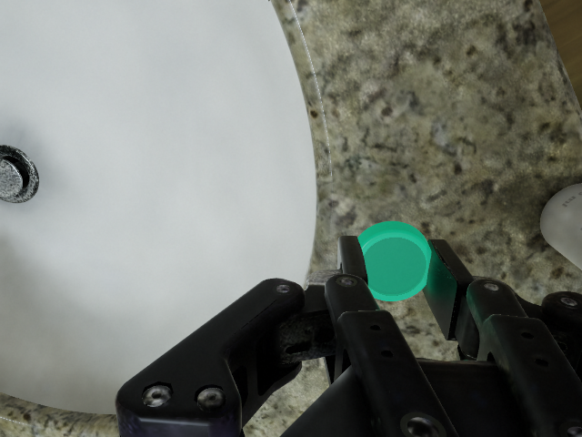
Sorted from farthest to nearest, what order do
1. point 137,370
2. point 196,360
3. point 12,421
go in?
point 137,370 → point 12,421 → point 196,360

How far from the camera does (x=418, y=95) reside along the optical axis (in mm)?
199

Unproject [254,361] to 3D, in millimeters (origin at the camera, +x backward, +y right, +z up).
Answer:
(-104, -9, -35)

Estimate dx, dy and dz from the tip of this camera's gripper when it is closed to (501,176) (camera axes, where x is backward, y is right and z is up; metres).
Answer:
(-0.041, 0.065, 0.037)

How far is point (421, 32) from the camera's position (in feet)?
0.623

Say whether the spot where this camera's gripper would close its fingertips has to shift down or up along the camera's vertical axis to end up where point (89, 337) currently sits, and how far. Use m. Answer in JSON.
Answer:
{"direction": "down", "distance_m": 0.089}

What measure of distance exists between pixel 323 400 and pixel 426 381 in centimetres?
2.0

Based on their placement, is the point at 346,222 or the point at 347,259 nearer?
the point at 347,259

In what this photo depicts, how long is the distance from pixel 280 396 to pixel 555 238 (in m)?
0.181

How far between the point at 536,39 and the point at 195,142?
244 millimetres

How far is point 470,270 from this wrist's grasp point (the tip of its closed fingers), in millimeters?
84

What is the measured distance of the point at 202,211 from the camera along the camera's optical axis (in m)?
0.363

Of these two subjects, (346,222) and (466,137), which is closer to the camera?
(466,137)

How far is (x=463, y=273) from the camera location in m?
0.136

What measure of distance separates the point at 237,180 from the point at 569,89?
22.1cm

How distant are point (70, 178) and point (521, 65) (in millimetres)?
369

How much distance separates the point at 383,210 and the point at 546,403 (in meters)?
0.152

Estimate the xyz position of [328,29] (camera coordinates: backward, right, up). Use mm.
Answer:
(-192, 17, 85)

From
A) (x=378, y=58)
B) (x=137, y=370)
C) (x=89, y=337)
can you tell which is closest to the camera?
(x=378, y=58)

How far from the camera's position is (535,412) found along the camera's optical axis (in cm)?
7.3

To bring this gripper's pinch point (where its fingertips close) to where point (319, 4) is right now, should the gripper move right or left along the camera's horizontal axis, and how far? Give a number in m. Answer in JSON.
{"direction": "left", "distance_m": 0.026}

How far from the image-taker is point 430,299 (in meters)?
0.154

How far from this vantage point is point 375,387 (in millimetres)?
77

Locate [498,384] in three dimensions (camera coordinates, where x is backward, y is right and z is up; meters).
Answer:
(-0.087, 0.042, -0.034)

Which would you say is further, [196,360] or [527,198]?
[527,198]

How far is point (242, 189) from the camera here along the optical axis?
0.334 metres

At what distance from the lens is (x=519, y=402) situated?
0.256ft
